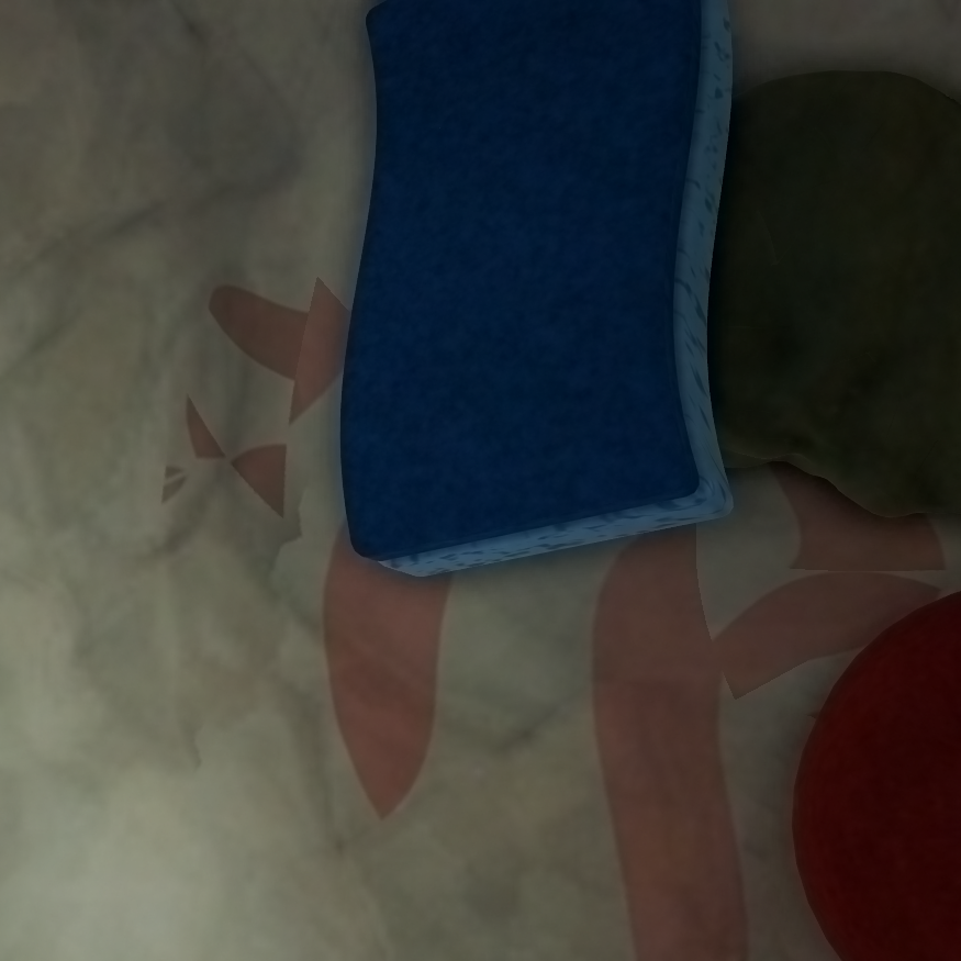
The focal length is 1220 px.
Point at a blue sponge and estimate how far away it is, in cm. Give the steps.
Location: (596, 154)
Opposite edges: (355, 288), (709, 287)
Apparent size = sqrt((709 - 355)^2 + (288 - 287)^2) = 354 px
Real size: about 6.3 cm
Depth = focal length * real size / apparent size = 1220 * 6.3 / 354 = 21.7 cm
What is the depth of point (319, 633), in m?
0.246
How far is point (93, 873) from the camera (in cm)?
18.3
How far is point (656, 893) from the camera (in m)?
0.202
